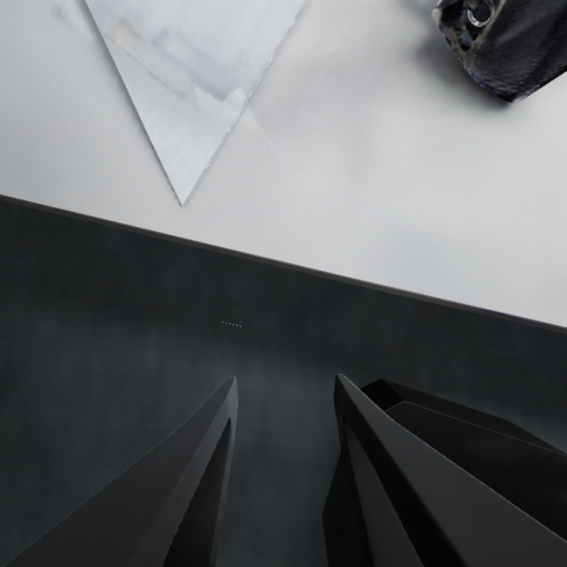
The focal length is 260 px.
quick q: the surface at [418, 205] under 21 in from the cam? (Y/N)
Y
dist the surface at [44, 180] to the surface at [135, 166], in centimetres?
I'd say 11.9 cm.
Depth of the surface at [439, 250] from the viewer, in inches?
That's 11.9 in.
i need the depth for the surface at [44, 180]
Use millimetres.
The camera is 328 mm from the surface at [44, 180].
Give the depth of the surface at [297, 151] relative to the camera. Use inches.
About 12.5 in from the camera.
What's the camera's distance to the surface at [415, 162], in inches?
I'd estimate 12.2 in.
